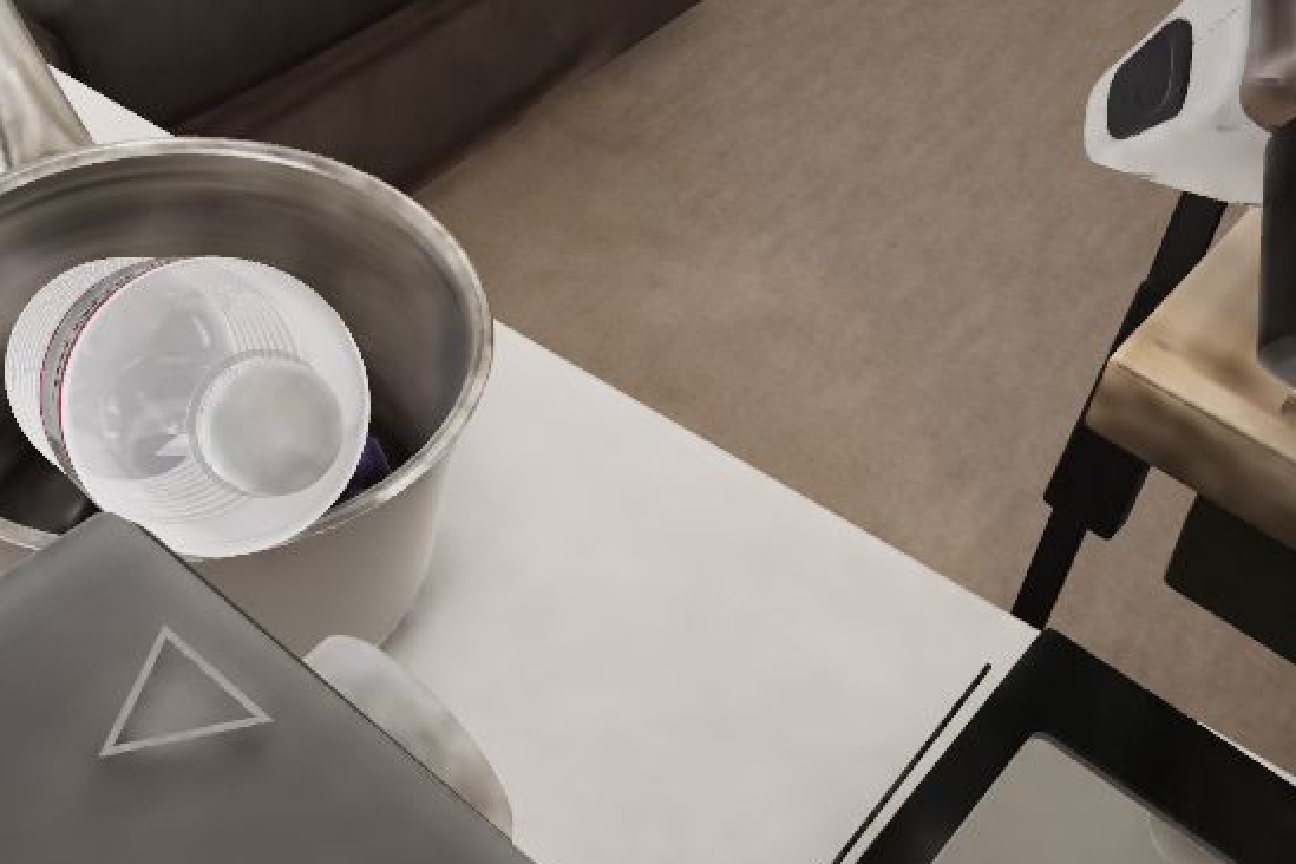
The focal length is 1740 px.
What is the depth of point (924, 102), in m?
2.08
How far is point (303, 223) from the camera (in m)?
0.50
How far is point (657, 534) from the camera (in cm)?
50.8
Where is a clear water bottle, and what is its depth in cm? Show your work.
Position in the image: (116, 367)
Endpoints: (187, 257), (187, 554)
Apparent span = 554 - 257 = 297 px
Actual span: about 6.1 cm
Depth = focal length * actual span / apparent span = 1740 * 6.1 / 297 = 35.7 cm
